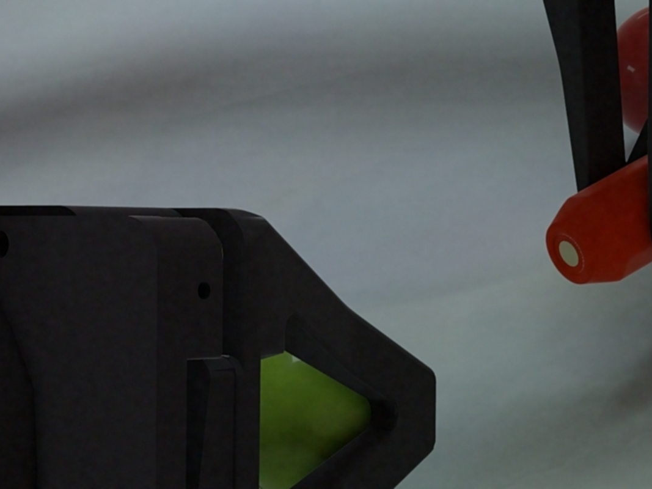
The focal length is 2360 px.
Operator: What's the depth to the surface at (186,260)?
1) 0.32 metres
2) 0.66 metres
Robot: 1) 0.32 metres
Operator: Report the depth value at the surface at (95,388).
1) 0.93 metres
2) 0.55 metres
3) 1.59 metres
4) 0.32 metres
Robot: 4) 0.32 metres
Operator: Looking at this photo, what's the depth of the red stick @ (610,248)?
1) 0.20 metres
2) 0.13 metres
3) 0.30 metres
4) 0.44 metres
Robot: 4) 0.44 metres
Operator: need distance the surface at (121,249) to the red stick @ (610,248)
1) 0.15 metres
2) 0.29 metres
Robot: 1) 0.15 metres
